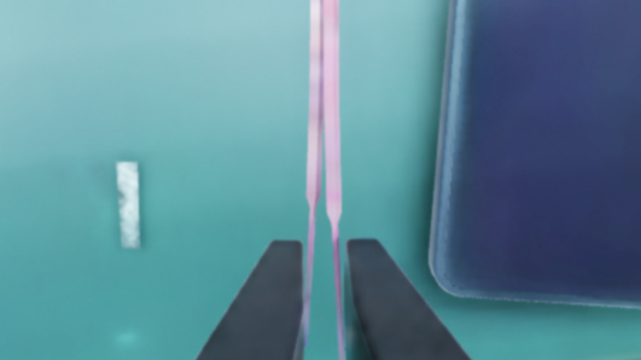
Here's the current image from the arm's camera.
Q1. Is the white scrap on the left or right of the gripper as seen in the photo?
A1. left

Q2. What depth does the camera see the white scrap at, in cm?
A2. 25.1 centimetres

